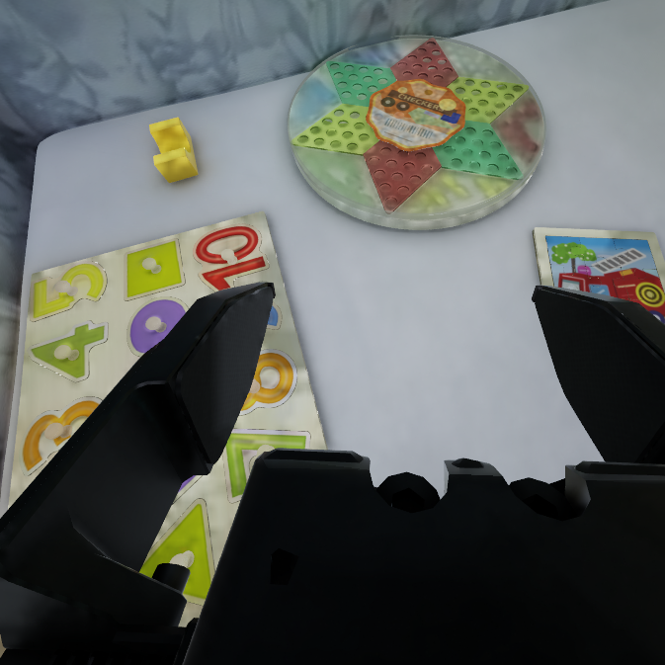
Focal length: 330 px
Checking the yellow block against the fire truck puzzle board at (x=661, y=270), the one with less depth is the fire truck puzzle board.
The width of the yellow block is 0.034 m.
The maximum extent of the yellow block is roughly 0.066 m.
